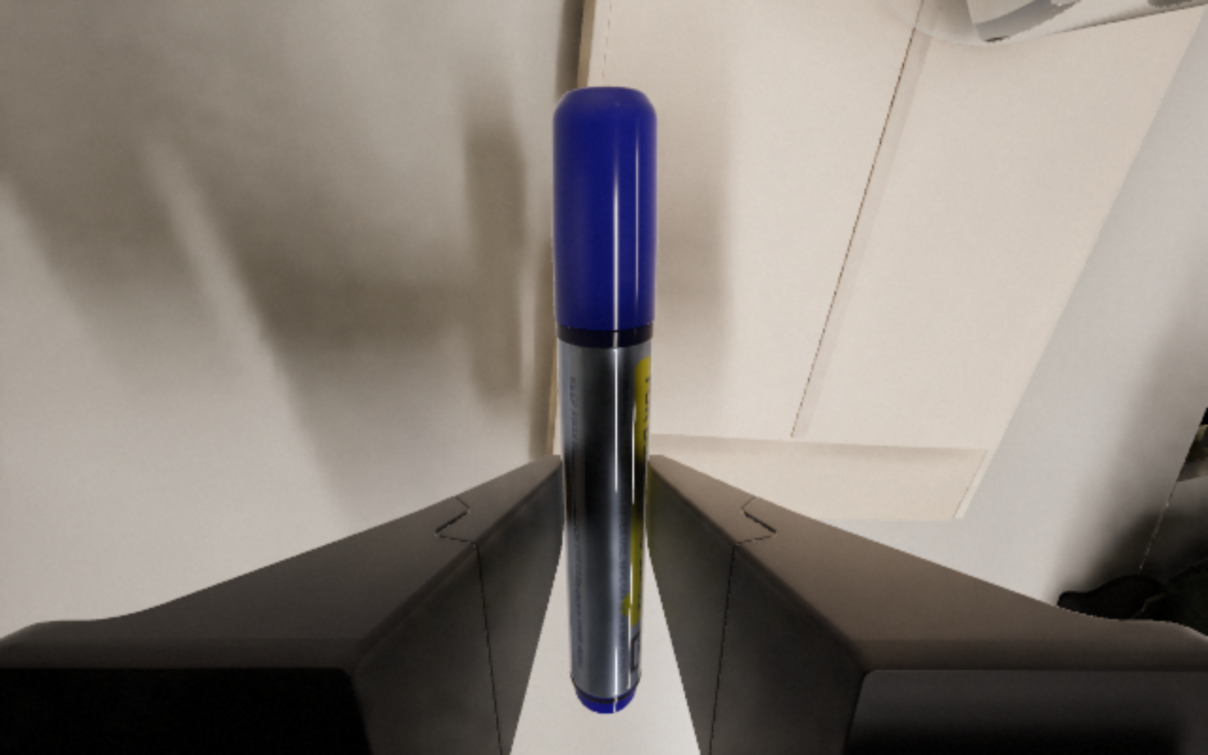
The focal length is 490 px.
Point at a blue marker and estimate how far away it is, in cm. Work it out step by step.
Position in the image: (610, 480)
Opposite edges: (564, 517), (645, 517)
Span in pixels = 645 - 564 = 81 px
Actual span: about 1.6 cm
Depth = focal length * actual span / span in pixels = 490 * 1.6 / 81 = 9.7 cm
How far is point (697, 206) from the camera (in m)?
0.145
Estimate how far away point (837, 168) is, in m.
0.147
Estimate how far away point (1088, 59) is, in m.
0.145
